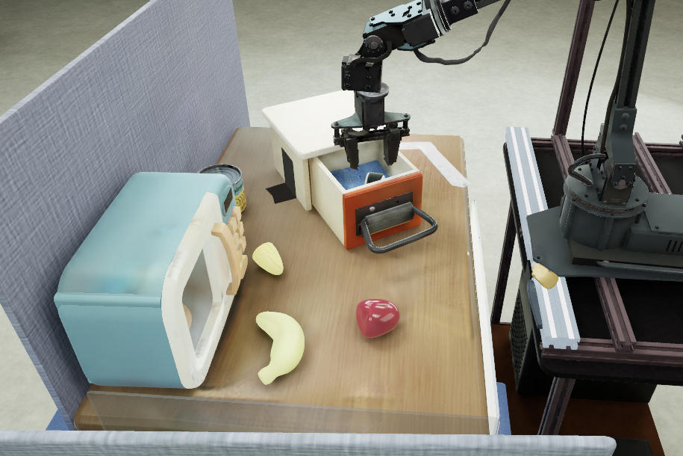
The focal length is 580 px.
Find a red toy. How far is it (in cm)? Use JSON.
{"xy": [383, 319], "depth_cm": 63.2}
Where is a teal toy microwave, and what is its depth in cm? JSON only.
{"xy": [166, 286], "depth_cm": 50.6}
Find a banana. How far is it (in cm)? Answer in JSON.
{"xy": [290, 350], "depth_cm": 60.1}
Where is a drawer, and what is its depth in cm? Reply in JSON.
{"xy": [380, 209], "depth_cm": 75.6}
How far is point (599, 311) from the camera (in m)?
0.744
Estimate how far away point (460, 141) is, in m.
1.002
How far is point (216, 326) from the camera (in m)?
0.627
